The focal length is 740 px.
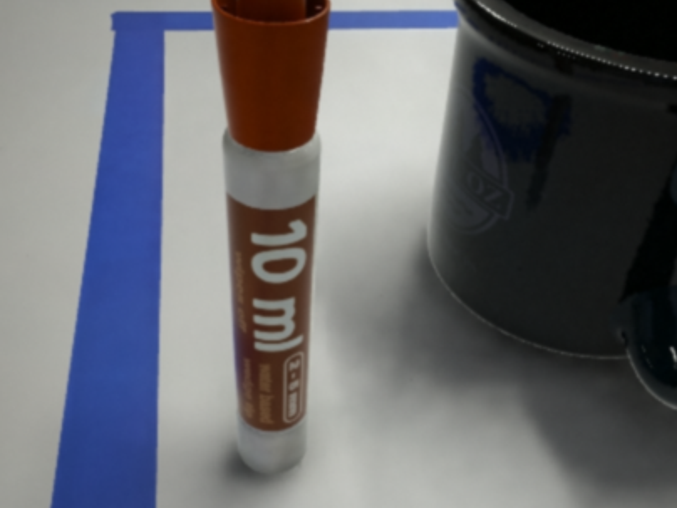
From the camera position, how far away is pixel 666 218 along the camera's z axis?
0.586 ft

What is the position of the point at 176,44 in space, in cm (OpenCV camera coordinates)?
(-7.8, -10.1, 35.9)

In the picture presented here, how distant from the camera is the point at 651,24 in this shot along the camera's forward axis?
23.4 cm

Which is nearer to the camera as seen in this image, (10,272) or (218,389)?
(218,389)

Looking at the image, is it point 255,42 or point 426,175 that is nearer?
point 255,42

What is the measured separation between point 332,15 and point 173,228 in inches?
7.64

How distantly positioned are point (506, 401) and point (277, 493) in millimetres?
68

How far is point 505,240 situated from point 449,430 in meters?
0.053

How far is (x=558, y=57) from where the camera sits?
161mm

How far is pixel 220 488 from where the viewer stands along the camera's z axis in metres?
0.177

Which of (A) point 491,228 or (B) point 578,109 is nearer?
(B) point 578,109

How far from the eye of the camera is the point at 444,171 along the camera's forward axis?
0.717 ft

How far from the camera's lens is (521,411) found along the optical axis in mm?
200

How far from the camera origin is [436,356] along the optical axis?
8.41 inches

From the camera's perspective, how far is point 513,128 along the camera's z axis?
182 mm

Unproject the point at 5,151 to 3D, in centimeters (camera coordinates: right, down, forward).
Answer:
(-12.5, -3.9, 28.1)

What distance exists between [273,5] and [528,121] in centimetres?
8.9

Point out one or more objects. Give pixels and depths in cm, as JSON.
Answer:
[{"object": "marker", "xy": [257, 195], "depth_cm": 12.6}]
